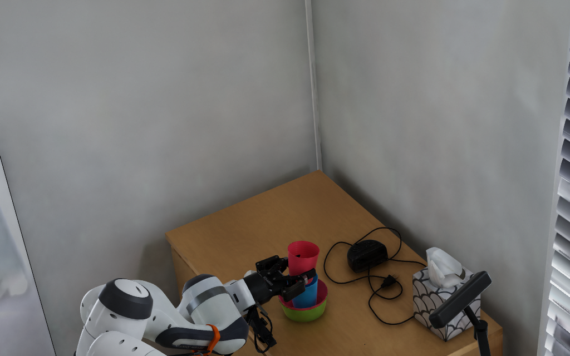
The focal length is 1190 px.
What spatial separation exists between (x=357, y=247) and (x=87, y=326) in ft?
3.040

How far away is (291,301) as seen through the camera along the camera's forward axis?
2866 millimetres

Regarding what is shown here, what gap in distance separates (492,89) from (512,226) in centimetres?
32.6

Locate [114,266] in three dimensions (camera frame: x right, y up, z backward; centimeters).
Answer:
(-46.3, -24.0, -323.6)

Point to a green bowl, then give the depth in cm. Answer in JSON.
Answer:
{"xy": [305, 314], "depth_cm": 279.0}

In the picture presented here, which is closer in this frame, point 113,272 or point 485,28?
point 485,28

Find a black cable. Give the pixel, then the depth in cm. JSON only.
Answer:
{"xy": [388, 283], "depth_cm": 287.9}

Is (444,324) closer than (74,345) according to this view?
Yes

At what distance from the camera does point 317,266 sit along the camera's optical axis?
2980 mm

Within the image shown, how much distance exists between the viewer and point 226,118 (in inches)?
124.97

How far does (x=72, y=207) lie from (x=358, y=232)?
2.438 ft

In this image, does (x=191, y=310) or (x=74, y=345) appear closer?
(x=191, y=310)

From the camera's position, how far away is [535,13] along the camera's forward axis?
2.262m

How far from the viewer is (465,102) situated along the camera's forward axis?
102.68 inches

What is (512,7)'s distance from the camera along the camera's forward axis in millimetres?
2323

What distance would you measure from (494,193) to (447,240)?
31.0cm

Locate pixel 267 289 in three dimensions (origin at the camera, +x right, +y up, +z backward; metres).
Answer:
(-0.040, -0.254, -2.705)

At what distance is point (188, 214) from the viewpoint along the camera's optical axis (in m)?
3.275

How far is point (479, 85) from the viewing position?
2532mm
